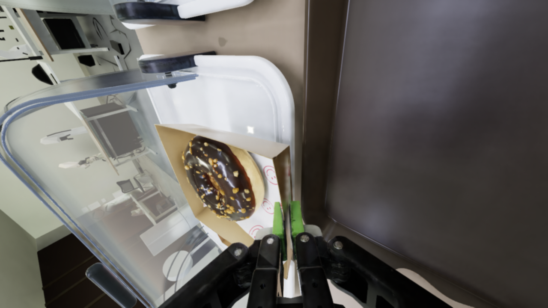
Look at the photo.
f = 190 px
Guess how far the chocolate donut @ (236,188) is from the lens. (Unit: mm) 153 mm
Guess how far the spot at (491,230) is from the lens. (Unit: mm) 127 mm
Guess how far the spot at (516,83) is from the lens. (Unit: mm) 93 mm
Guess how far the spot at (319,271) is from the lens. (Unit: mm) 87 mm
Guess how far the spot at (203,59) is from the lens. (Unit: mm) 197 mm
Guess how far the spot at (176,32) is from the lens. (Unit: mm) 259 mm
